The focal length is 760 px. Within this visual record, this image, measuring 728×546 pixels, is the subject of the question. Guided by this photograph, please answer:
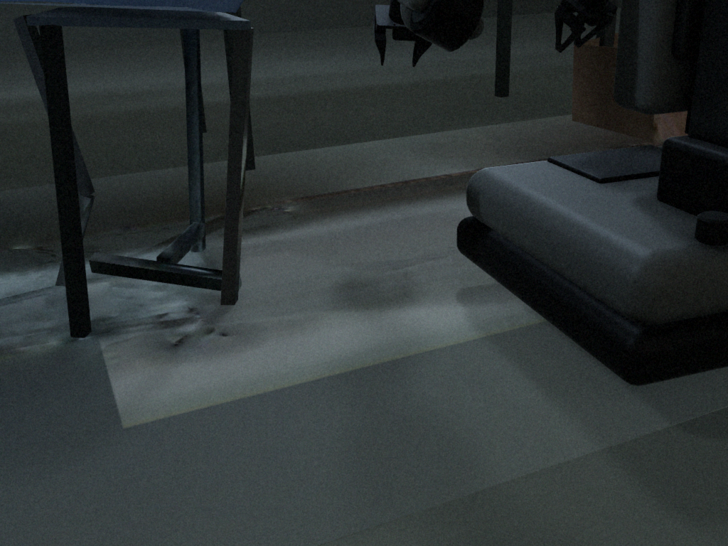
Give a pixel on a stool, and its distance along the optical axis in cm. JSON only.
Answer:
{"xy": [80, 203], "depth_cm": 130.2}

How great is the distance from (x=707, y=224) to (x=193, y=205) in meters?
0.928

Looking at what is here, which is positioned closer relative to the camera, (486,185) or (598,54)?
(486,185)

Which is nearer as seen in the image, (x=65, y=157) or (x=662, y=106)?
(x=662, y=106)

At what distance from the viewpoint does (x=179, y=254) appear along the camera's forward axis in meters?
1.335

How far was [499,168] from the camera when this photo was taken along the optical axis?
46.83 inches

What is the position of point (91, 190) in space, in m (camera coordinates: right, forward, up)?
(-0.471, 1.307, 0.142)

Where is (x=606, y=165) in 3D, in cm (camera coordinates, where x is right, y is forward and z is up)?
(37.2, 116.0, 16.5)

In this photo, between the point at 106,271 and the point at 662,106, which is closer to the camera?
the point at 662,106

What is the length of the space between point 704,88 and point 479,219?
0.381m

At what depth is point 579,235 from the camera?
36.77 inches

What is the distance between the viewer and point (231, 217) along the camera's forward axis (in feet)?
3.896

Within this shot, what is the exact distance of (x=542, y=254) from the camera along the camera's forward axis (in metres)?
1.010

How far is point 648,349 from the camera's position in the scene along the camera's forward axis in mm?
838

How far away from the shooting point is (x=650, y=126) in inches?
85.01

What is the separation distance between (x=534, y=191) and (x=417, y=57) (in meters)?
0.445

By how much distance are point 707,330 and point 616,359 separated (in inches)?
4.25

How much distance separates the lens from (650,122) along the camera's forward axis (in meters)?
2.155
